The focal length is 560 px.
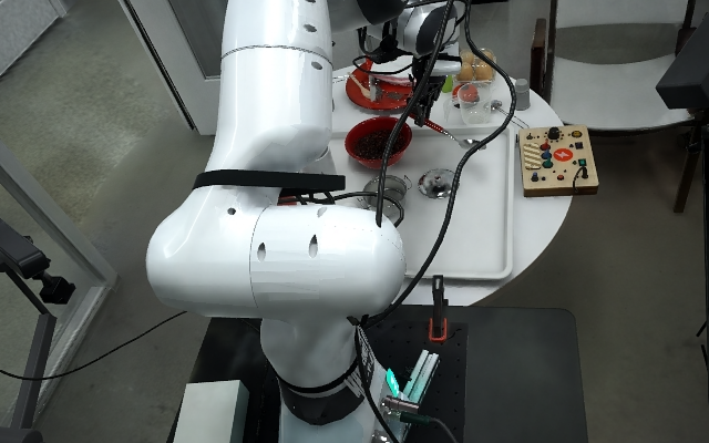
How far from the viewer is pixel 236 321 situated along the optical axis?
3.186 ft

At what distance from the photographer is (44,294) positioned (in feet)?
2.67

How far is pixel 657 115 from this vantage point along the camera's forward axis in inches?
68.42

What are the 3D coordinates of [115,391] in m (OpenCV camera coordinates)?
(-0.834, 0.594, 1.969)

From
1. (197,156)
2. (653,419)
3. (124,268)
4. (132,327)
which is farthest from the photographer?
(197,156)

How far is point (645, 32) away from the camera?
2.12 m

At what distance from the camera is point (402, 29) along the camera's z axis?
96.6 centimetres

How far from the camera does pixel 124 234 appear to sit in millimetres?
2492

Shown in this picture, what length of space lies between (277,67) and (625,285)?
5.513 ft

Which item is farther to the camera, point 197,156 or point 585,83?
point 197,156

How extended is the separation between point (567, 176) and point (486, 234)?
0.22 meters

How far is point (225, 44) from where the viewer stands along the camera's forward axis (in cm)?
53.4

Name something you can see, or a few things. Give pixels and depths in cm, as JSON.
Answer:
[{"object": "red plate", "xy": [387, 102], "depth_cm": 152.5}, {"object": "wooden busy board", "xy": [542, 163], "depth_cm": 123.1}, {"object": "red bowl", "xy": [365, 129], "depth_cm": 139.9}, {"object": "silver lid", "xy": [441, 185], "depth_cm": 126.2}, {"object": "clear measuring cup", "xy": [471, 93], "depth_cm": 139.4}, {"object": "red handled utensil", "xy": [470, 144], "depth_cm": 122.4}]

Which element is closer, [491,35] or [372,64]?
[372,64]

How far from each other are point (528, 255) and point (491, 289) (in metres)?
0.11

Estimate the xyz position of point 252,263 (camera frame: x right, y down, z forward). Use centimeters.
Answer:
(-9.0, 3.6, 49.5)

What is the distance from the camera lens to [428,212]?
123.6 centimetres

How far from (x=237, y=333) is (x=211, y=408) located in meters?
0.15
